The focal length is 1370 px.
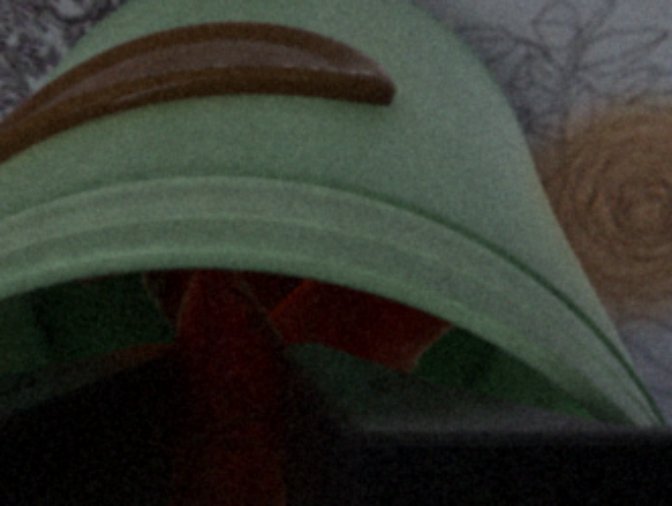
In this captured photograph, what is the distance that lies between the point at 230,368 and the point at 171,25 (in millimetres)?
83

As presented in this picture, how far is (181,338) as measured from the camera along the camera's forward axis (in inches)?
6.15

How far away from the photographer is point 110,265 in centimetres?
11.7

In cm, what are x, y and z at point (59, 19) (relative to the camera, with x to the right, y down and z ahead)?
(-5.4, -4.6, 26.7)

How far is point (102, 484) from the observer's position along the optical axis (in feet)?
0.44

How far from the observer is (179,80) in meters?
0.17

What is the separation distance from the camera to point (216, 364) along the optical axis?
0.511 ft

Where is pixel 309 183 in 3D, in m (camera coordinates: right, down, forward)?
(-0.003, -0.007, 0.136)

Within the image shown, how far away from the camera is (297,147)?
14.6 centimetres

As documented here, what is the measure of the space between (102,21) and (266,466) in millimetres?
123

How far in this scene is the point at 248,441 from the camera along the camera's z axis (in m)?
0.17

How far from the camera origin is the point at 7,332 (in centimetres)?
25.9

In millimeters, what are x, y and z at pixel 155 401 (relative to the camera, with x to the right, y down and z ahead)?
(-20, 16, 152)

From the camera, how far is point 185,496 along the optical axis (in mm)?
175
